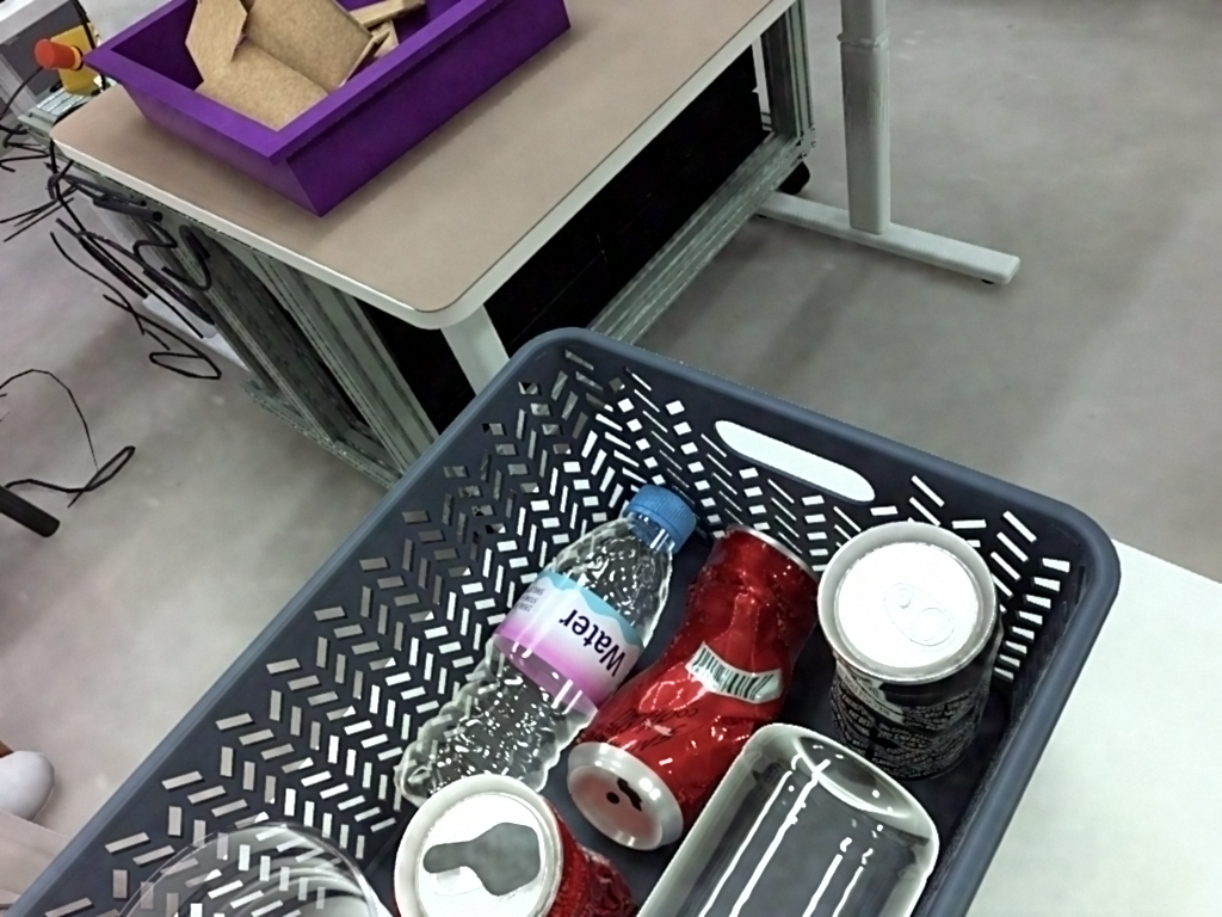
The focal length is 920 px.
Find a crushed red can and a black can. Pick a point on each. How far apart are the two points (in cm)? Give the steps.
Crushed red can: at (723, 639), depth: about 35.1 cm
Black can: at (917, 594), depth: about 27.7 cm
Gap across the image: about 5.7 cm
Depth gap = 35.1 - 27.7 = 7.4 cm
Total distance = sqrt(gap across the image^2 + depth gap^2) = sqrt(5.7^2 + 7.4^2) = 9.3 cm
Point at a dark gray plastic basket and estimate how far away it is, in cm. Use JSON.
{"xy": [1014, 705], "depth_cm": 34.3}
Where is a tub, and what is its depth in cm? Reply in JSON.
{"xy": [366, 114], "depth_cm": 68.1}
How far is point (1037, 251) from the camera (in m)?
1.66
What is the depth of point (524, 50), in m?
0.75
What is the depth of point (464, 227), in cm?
64.1
